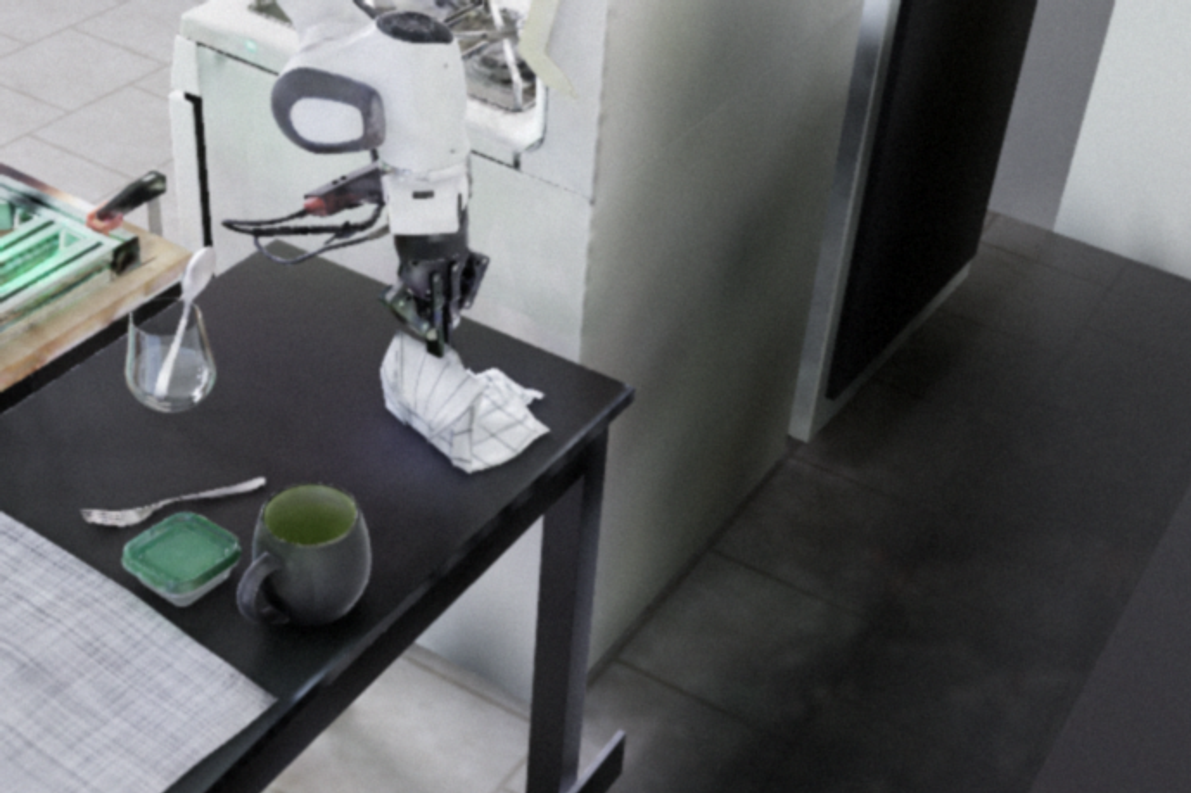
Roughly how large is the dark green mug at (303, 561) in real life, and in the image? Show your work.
Physical span ≈ 13.0 cm
Opposite edges: (303, 482), (303, 624)
Apparent span = 624 − 482 = 142 px
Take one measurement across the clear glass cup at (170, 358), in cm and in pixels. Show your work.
Physical span ≈ 12.1 cm
Opposite edges: (170, 297), (170, 412)
Apparent span = 412 − 297 = 115 px
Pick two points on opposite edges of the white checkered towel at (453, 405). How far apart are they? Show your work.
Physical span ≈ 17.5 cm
Opposite edges: (381, 368), (528, 444)
Apparent span = √((528 − 381)² + (444 − 368)²) = 165 px
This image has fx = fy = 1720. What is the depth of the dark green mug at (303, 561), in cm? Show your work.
Distance = focal length × physical span / apparent span = 1720 × 13.0 / 142 = 157.5 cm
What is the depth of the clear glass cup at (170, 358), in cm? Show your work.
Distance = focal length × physical span / apparent span = 1720 × 12.1 / 115 = 181.0 cm
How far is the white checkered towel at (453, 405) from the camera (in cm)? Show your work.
Distance = focal length × physical span / apparent span = 1720 × 17.5 / 165 = 182.4 cm
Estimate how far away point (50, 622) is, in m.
1.537
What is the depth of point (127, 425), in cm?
178.6
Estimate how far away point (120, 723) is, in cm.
146.6
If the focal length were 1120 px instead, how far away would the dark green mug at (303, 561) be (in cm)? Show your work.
Distance = focal length × physical span / apparent span = 1120 × 13.0 / 142 = 102.5 cm
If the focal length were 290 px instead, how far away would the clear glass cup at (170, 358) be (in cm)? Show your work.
Distance = focal length × physical span / apparent span = 290 × 12.1 / 115 = 30.5 cm
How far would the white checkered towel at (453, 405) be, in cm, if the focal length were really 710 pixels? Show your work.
Distance = focal length × physical span / apparent span = 710 × 17.5 / 165 = 75.3 cm
